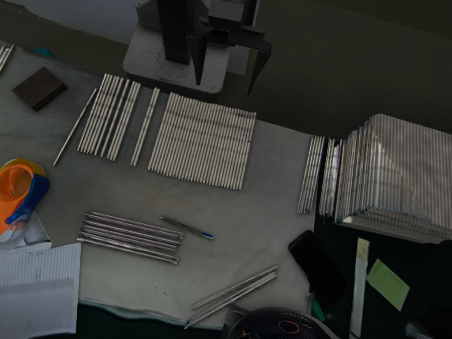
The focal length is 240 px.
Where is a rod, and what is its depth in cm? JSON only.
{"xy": [132, 251], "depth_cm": 56.9}
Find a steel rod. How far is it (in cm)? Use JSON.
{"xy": [68, 137], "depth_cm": 61.3}
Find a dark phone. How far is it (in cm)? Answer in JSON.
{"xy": [308, 242], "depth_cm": 62.3}
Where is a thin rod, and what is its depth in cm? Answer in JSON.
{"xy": [232, 161], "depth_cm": 65.2}
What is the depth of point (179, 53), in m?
1.17
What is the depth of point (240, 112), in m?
0.69
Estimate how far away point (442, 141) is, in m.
0.59
